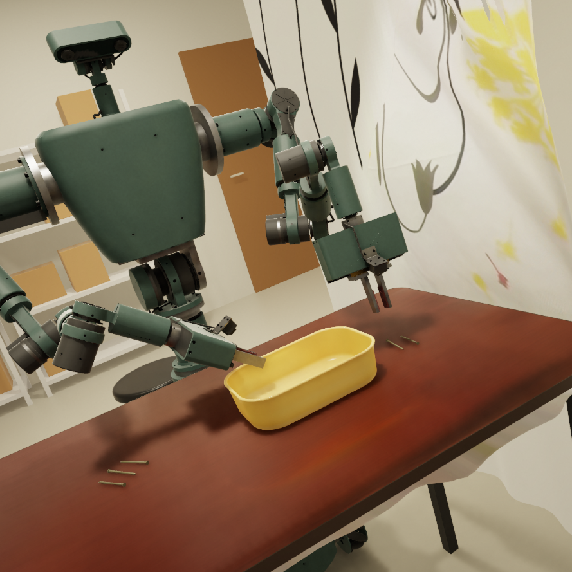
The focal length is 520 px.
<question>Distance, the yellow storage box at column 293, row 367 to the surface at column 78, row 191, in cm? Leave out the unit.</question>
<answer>57.6</answer>
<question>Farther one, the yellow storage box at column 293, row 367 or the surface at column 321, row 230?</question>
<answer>surface at column 321, row 230</answer>
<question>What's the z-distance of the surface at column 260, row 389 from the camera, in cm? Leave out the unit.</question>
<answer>91.1</answer>
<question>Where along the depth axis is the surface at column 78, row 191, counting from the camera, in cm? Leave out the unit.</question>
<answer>108.6</answer>
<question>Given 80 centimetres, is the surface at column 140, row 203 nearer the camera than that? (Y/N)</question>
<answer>N.</answer>
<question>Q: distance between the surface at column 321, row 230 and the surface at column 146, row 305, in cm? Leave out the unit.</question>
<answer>44.5</answer>
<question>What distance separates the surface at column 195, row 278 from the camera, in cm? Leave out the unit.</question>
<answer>126.7</answer>
